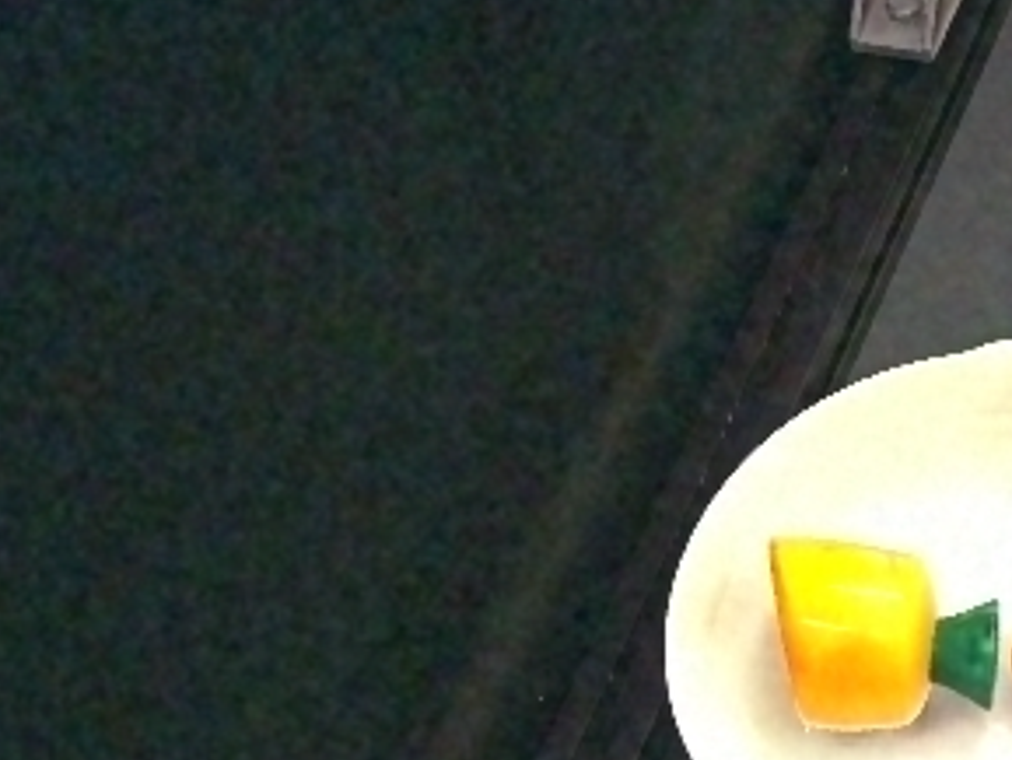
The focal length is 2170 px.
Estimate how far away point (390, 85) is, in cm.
32.3
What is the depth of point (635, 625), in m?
0.421
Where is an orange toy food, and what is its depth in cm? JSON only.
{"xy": [891, 649], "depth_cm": 39.0}
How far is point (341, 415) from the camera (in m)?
0.332
